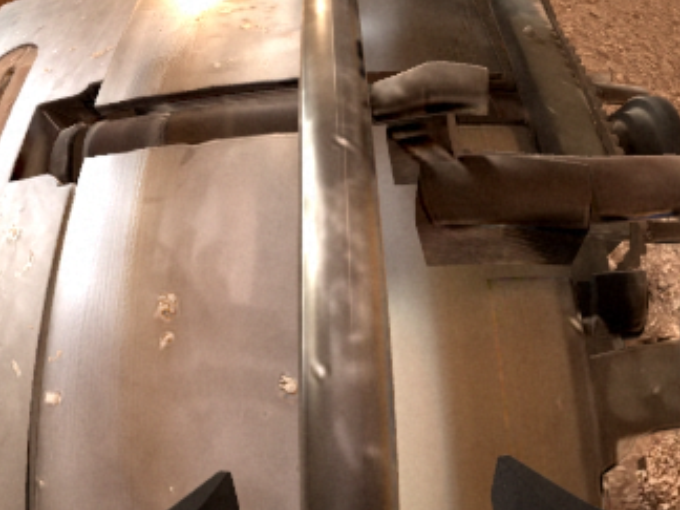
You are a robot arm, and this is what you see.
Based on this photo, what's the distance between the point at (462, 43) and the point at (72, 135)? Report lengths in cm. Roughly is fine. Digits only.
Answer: 36
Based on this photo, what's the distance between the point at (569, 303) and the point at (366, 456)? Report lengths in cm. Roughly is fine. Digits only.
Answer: 21
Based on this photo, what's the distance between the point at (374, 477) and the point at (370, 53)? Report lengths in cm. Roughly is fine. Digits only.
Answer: 34
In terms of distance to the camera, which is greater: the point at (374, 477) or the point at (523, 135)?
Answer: point at (523, 135)
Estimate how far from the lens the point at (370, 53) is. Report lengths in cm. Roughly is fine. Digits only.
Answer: 37
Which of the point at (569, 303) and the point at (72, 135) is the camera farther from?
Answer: point at (72, 135)
